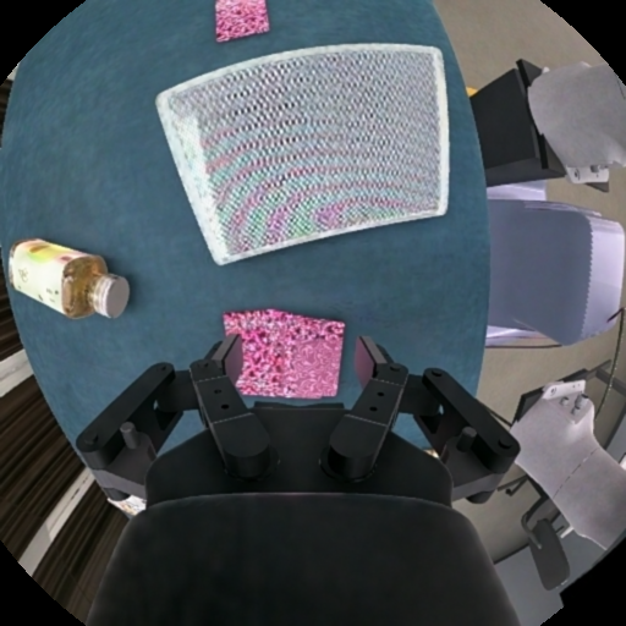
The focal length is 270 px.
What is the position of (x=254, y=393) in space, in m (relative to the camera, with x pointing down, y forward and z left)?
(0.088, 0.278, 0.064)

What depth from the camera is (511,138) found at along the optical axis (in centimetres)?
24.3

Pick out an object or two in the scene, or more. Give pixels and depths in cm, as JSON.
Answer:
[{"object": "bottle", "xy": [34, 263], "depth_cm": 16.6}]

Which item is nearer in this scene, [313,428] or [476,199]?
[313,428]

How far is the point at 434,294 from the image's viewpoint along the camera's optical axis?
0.847ft

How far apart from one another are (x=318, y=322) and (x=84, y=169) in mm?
328

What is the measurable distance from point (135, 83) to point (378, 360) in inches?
14.44

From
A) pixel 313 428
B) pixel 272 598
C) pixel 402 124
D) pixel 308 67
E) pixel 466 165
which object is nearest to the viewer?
pixel 272 598

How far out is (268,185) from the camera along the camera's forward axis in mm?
168

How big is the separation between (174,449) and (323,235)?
6.91 inches

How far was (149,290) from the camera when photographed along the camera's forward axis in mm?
243

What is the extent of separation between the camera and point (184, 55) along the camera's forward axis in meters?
0.167

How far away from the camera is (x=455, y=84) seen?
0.188 meters

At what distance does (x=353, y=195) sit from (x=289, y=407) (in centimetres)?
15.6

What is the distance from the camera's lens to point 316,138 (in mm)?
150

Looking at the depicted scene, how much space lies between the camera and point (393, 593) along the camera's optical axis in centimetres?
1.4

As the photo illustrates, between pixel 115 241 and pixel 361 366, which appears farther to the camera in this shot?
pixel 115 241

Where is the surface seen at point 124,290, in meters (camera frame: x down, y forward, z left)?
(-0.023, 0.220, 0.189)
